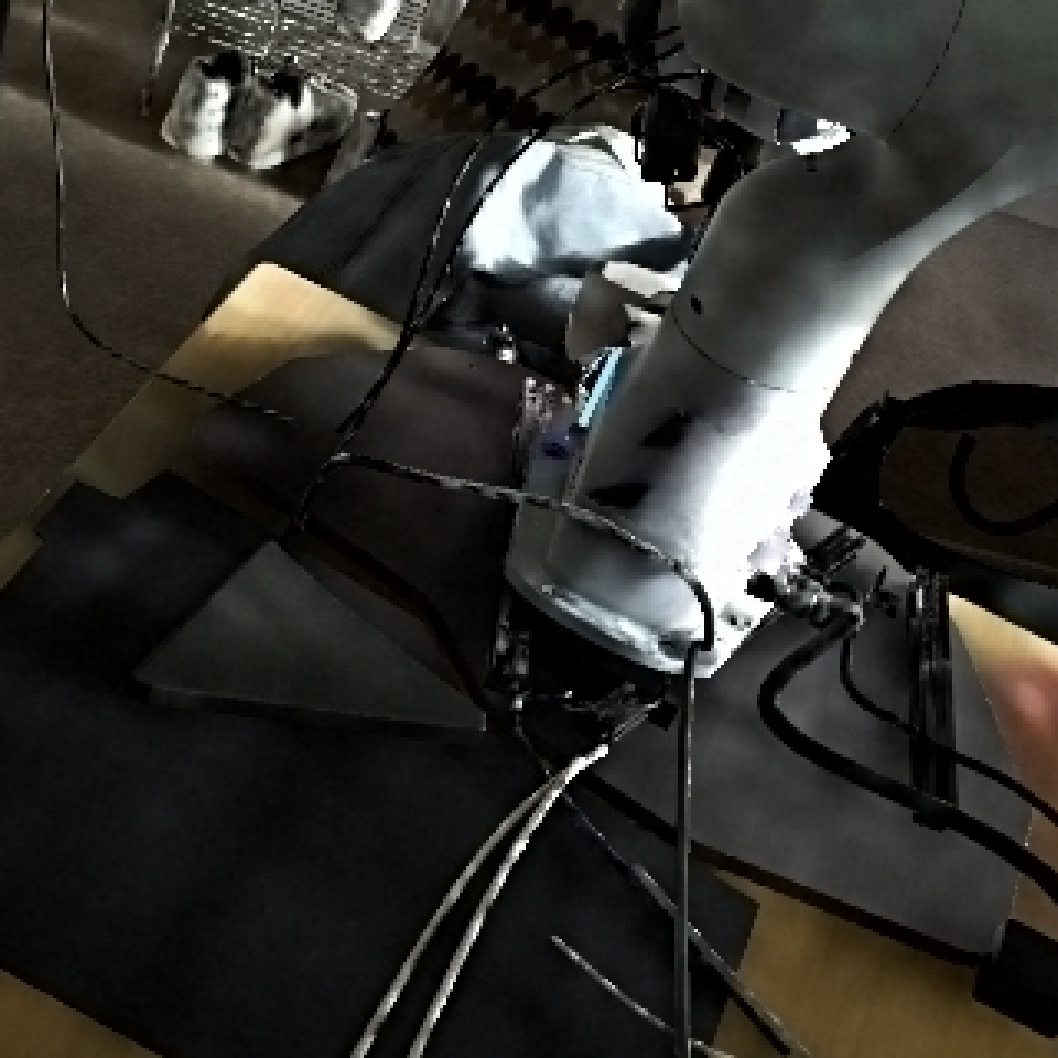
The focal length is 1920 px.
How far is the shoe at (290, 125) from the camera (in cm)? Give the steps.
True size: about 15.7 cm
Endpoints: (269, 168), (317, 73)
Size in the image = sqrt((317 - 269)^2 + (168 - 73)^2) = 106 px
Depth = focal length * true size / size in the image = 1920 * 15.7 / 106 = 284.4 cm
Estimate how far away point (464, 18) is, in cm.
198.5
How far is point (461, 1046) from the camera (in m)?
0.978
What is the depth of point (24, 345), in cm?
245.6
